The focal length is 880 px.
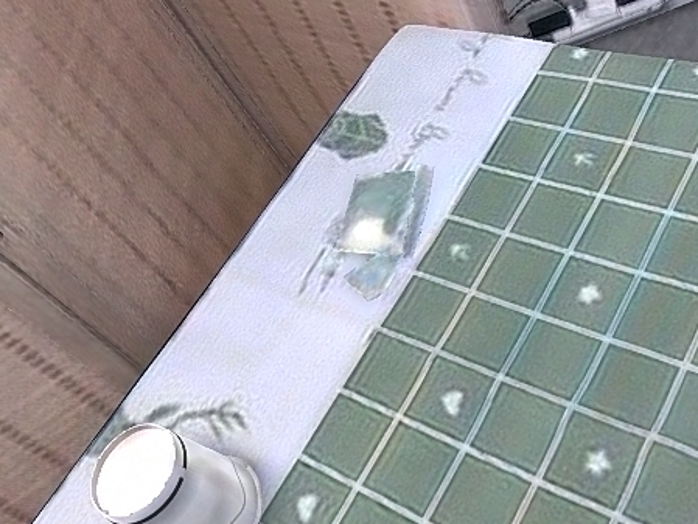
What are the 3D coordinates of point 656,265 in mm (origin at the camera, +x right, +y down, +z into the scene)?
(194, 2, 539)

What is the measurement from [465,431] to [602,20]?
139.5 cm

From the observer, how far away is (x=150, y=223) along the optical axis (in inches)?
34.63

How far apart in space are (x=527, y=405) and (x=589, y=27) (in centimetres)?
137.5

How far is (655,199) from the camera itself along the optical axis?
56.6 cm

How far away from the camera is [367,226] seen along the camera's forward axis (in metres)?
0.647

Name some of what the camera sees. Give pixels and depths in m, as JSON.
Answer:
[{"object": "white cup", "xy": [188, 482], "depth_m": 0.511}]

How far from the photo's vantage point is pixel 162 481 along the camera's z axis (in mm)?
507

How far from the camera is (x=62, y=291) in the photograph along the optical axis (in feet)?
2.335

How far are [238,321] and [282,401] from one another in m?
0.084

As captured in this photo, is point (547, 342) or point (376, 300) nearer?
point (547, 342)

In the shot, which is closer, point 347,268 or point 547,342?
point 547,342

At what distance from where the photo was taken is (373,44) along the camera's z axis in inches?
37.16

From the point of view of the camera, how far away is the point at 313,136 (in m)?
1.186

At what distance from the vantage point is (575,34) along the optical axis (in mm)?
1723

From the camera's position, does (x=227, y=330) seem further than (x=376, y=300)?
Yes

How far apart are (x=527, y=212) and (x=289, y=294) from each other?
0.183 metres

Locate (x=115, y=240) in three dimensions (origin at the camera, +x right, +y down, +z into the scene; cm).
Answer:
(-20.9, -2.1, 81.2)
